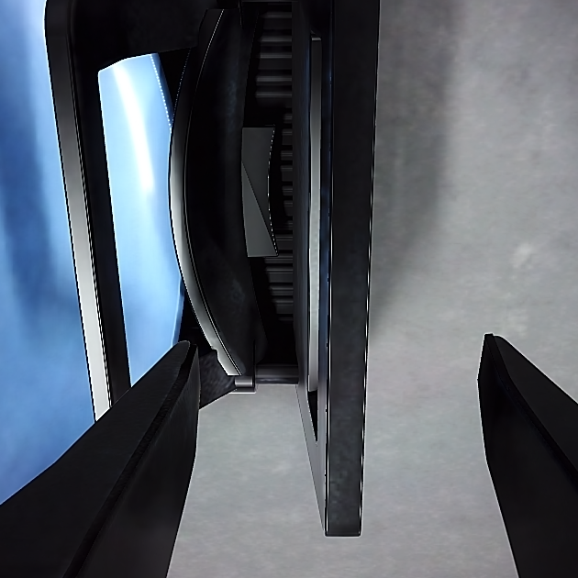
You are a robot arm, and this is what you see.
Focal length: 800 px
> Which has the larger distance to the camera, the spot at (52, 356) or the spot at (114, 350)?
spot at (52, 356)
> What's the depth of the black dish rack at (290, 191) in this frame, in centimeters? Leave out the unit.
21.8
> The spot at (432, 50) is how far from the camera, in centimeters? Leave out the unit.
20.7
